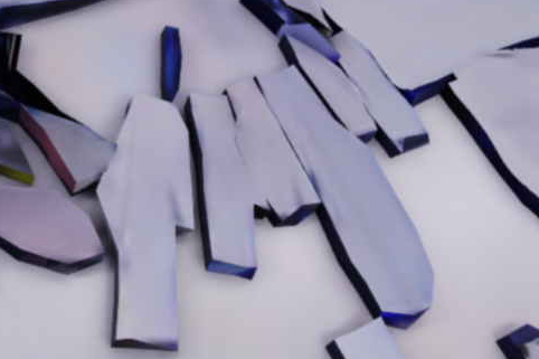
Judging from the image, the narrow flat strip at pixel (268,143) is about 17.9 cm long.
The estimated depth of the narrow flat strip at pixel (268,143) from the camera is 92.9 cm.
